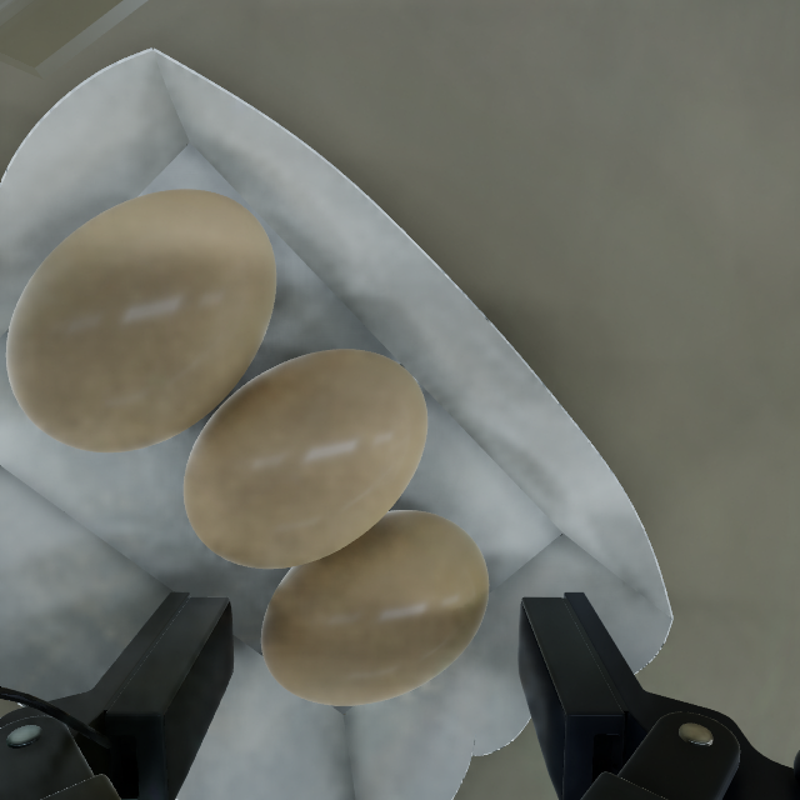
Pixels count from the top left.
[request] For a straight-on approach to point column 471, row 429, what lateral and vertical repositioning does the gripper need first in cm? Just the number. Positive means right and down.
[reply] (2.4, -4.5)
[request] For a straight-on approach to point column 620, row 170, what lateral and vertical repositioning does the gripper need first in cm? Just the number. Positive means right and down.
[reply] (5.9, -10.9)
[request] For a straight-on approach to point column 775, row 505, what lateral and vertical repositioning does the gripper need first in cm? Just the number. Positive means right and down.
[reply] (12.0, -1.7)
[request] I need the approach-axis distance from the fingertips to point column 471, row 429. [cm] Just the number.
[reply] 0.9
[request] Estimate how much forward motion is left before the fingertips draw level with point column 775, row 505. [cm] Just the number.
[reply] 3.4
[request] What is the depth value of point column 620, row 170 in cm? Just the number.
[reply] 15.9
